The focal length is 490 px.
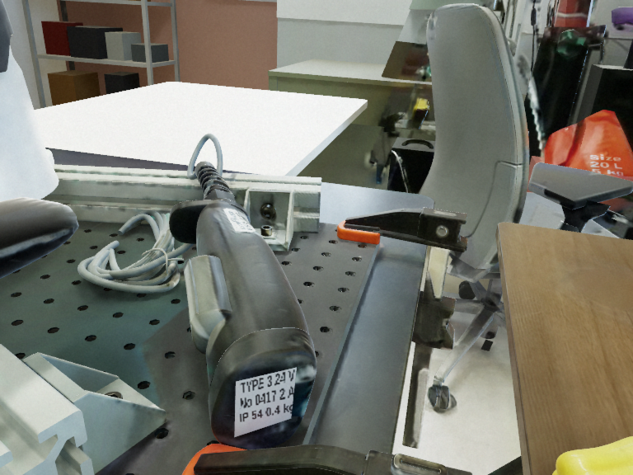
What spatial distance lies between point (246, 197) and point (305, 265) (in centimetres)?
7.9

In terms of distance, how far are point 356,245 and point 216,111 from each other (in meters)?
0.853

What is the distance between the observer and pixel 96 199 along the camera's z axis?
0.438 meters

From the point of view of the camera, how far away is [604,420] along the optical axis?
0.336 m

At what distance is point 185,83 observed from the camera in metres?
1.554

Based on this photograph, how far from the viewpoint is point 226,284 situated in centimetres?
24.6

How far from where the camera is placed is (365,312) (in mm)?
341

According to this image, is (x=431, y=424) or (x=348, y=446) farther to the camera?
(x=431, y=424)

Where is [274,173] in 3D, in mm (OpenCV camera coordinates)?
(-63, -97, 747)

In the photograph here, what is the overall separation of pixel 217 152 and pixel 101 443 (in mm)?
271

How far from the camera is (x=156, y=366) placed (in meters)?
0.262

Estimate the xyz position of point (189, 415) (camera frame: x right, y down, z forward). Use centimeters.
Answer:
(-5.9, 8.3, 23.2)

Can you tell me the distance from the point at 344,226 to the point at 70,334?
0.227m

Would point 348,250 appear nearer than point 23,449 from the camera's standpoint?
No

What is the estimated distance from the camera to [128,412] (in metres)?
0.206

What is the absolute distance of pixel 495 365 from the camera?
149.2 cm

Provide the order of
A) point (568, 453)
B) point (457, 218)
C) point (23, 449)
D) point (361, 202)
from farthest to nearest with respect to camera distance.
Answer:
point (361, 202), point (457, 218), point (568, 453), point (23, 449)

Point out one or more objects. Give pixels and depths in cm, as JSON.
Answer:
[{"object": "grey cable", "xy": [218, 159], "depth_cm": 41.2}]
